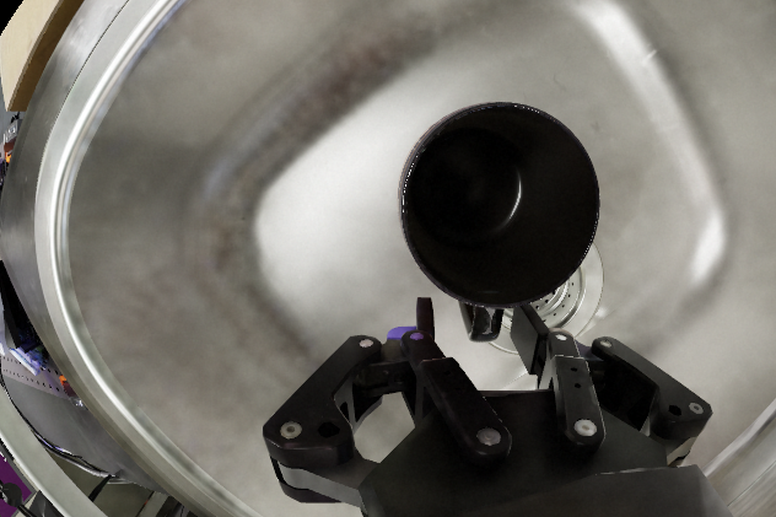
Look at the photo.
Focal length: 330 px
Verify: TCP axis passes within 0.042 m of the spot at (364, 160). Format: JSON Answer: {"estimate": false}
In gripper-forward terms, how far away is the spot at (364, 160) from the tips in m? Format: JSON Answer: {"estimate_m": 0.08}
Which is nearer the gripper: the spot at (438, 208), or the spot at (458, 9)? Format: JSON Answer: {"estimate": "spot at (438, 208)"}
